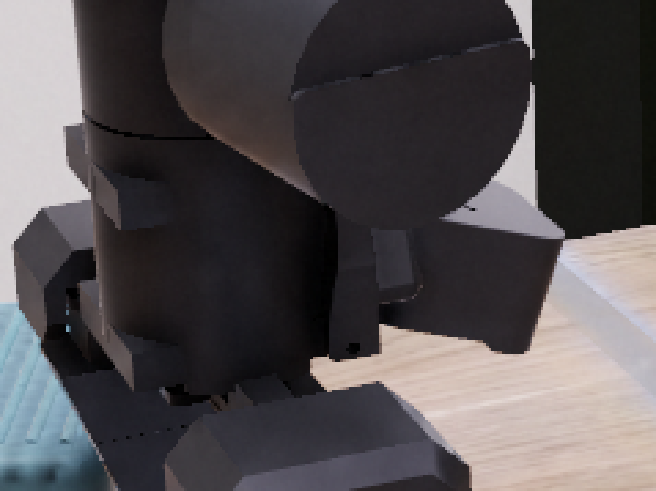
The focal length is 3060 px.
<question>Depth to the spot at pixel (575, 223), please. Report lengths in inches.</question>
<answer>80.9</answer>
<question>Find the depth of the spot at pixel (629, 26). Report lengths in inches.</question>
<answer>75.3</answer>
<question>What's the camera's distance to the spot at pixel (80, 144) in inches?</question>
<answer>28.7</answer>
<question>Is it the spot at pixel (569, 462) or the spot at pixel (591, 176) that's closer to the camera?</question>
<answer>spot at pixel (569, 462)</answer>
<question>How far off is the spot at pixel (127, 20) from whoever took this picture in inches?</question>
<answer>27.2</answer>
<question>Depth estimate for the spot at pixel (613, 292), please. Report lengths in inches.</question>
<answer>40.2</answer>
